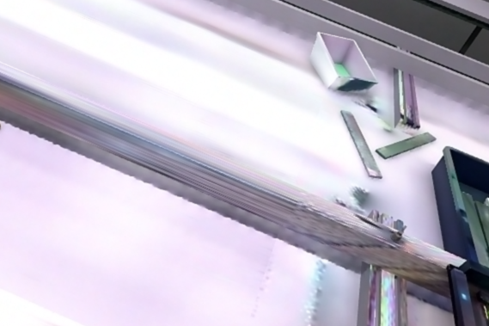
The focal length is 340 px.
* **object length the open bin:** 17.5 centimetres
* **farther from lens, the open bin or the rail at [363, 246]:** The open bin
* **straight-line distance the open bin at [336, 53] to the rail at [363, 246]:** 61.2 centimetres
